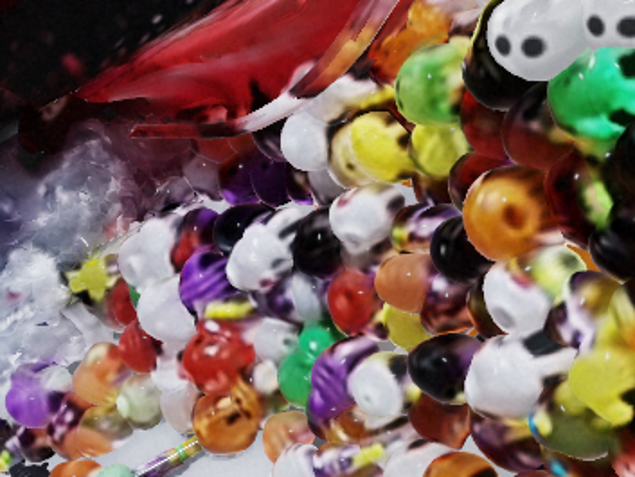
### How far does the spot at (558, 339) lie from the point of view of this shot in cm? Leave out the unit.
40.1

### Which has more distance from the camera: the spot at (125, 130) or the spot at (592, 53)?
spot at (125, 130)

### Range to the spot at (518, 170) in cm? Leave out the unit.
41.6

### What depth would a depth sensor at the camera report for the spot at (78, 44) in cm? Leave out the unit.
55.5

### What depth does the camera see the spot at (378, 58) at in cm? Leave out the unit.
49.8

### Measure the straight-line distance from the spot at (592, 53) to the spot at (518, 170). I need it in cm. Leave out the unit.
5.6

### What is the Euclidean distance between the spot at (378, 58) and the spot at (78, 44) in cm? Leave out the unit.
17.9

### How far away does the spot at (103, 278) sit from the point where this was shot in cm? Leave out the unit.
62.1

